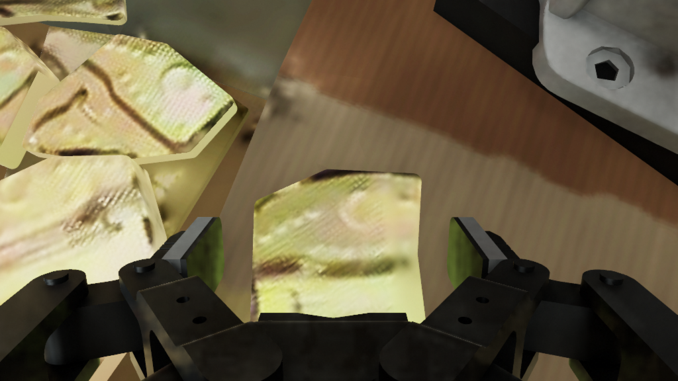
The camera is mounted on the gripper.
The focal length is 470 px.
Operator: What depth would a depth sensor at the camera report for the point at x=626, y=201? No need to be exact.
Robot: 18 cm.
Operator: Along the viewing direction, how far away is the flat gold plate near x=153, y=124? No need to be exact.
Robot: 18 cm.
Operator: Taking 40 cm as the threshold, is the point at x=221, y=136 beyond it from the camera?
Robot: No.
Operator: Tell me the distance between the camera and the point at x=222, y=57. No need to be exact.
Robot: 21 cm.
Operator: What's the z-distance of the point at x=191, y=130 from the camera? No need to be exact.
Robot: 18 cm.
